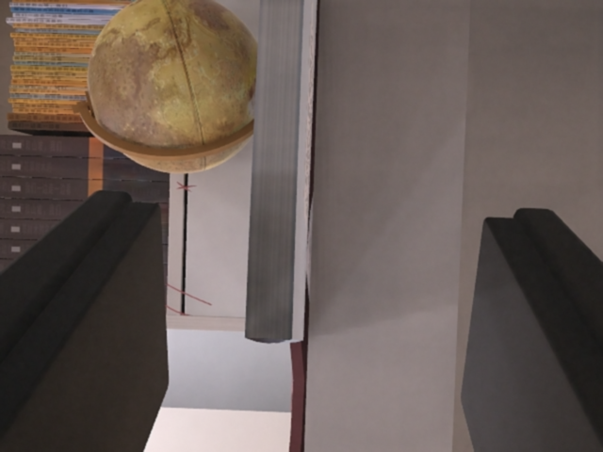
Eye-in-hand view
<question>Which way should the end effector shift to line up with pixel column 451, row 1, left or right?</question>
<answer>Right, judging by the image.</answer>
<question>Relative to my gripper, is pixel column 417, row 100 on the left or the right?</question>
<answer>The answer is right.</answer>
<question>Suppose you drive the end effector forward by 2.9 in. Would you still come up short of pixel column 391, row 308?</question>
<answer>no</answer>
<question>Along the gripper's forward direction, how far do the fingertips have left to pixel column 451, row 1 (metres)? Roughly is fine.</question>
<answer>About 0.07 m along the axis.</answer>
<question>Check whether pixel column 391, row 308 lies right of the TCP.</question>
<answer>yes</answer>
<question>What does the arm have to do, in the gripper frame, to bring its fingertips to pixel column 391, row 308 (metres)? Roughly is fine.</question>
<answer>The gripper should go 0.01 m to the right, 0.03 m down and 0.05 m forward.</answer>
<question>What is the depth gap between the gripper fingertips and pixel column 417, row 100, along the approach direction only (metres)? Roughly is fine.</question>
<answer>Roughly 0.07 m.</answer>
